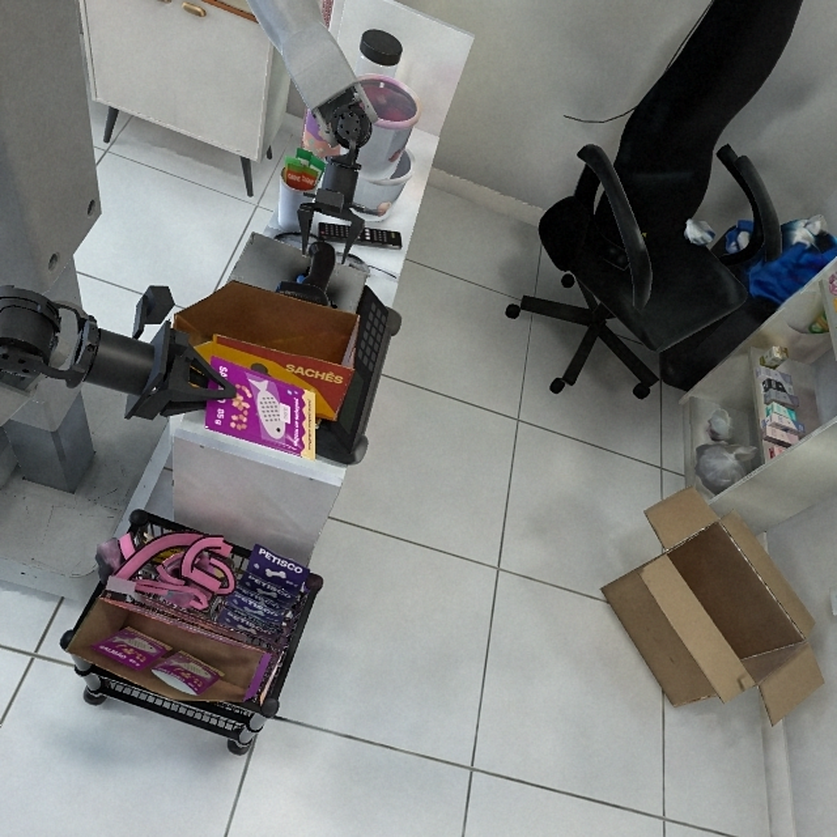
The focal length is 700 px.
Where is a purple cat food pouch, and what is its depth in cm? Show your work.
Pixel: (195, 680)
Edge pixels: (163, 661), (210, 686)
Apparent size = sqrt((210 - 163)^2 + (686 - 661)^2) = 53 px
Actual size: about 9.4 cm
Depth = focal length * actual size / apparent size = 700 * 9.4 / 53 = 124.2 cm
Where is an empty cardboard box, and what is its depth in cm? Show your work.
Pixel: (735, 616)
Edge pixels: (664, 549), (781, 717)
Apparent size = sqrt((781 - 664)^2 + (717 - 549)^2) = 205 px
Actual size: about 62.3 cm
Depth = focal length * actual size / apparent size = 700 * 62.3 / 205 = 212.7 cm
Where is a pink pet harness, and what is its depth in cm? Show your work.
Pixel: (199, 577)
Edge pixels: (96, 561), (233, 572)
Apparent size = sqrt((233 - 96)^2 + (572 - 561)^2) = 137 px
Actual size: about 25.0 cm
Depth = focal length * actual size / apparent size = 700 * 25.0 / 137 = 127.7 cm
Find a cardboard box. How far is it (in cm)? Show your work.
Pixel: (237, 657)
Edge pixels: (79, 626), (257, 689)
Apparent size = sqrt((257 - 79)^2 + (689 - 626)^2) = 189 px
Actual size: about 32.2 cm
Depth = focal length * actual size / apparent size = 700 * 32.2 / 189 = 119.3 cm
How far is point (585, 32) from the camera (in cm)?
237.1
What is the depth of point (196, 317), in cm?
107.8
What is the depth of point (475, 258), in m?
2.842
